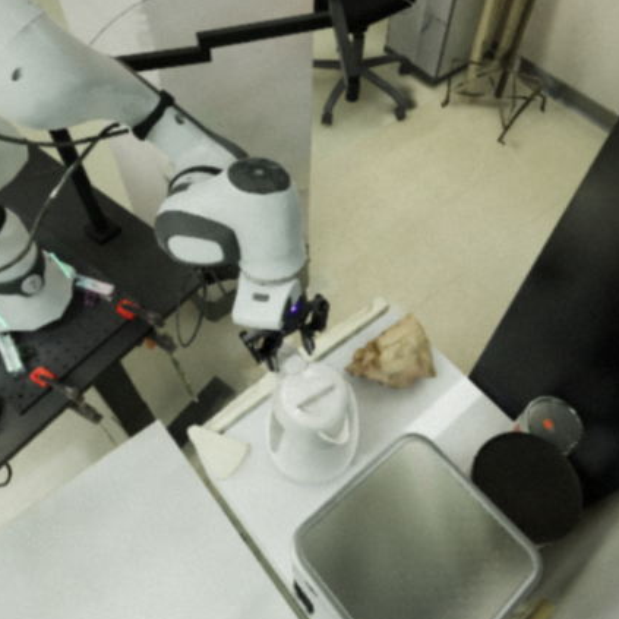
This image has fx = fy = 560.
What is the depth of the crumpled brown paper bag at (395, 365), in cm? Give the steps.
Actual size ≈ 11.0 cm
Opposite edges: (376, 337), (410, 386)
Apparent size = √((410 − 376)² + (386 − 337)²) = 60 px
Distance from the camera = focal length × actual size ÷ apparent size = 560 × 11.0 ÷ 60 = 102.7 cm
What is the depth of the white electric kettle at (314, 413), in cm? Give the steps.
Actual size ≈ 13.5 cm
Opposite edges: (269, 408), (356, 418)
Apparent size = √((356 − 269)² + (418 − 408)²) = 88 px
Distance from the camera = focal length × actual size ÷ apparent size = 560 × 13.5 ÷ 88 = 85.9 cm
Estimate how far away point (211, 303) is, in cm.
202.8
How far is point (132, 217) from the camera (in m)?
1.323
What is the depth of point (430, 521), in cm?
59.6
